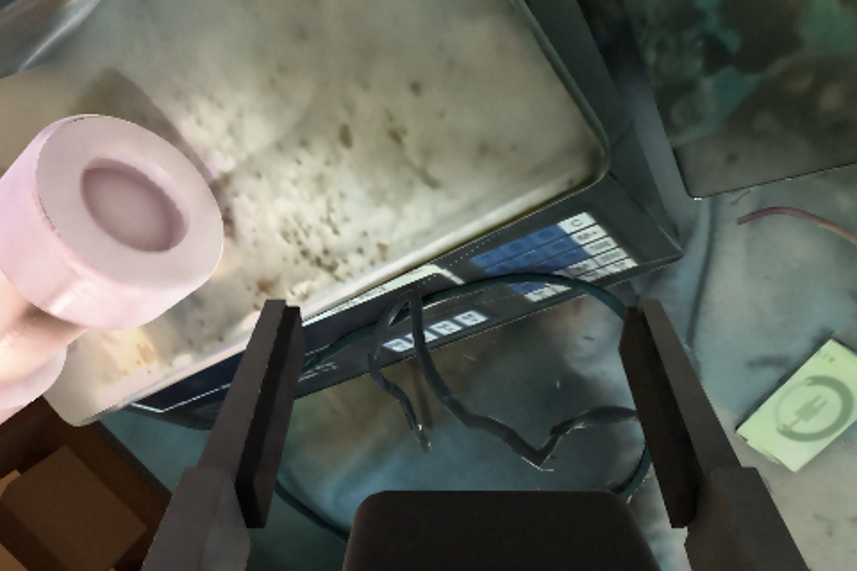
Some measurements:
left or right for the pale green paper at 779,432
My answer: right.
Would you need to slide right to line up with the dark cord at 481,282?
yes
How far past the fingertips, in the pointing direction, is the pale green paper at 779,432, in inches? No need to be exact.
4 in more.
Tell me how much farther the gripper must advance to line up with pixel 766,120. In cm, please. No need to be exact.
Approximately 13 cm.
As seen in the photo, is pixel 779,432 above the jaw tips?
No.
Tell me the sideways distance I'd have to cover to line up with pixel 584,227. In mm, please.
That's 54 mm to the right.
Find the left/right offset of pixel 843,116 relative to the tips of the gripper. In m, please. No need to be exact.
From here, 0.14 m to the right.
